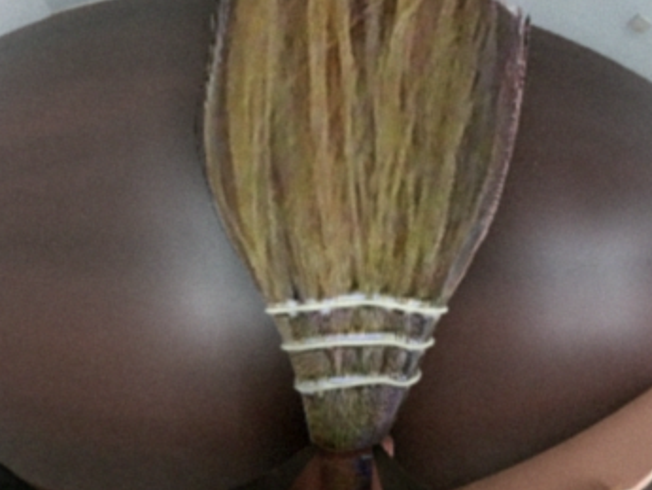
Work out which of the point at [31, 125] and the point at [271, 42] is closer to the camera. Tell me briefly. The point at [271, 42] is closest.
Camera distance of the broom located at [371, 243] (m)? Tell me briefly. About 0.107m.
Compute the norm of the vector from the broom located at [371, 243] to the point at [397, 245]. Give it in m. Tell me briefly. approx 0.008m
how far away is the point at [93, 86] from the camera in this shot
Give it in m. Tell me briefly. It's about 0.145m away.
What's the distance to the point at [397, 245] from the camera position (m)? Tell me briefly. Around 0.107m.
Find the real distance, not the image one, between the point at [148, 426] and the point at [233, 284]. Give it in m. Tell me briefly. Estimated: 0.072m.
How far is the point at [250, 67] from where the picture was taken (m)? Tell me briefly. Somewhere near 0.113m.
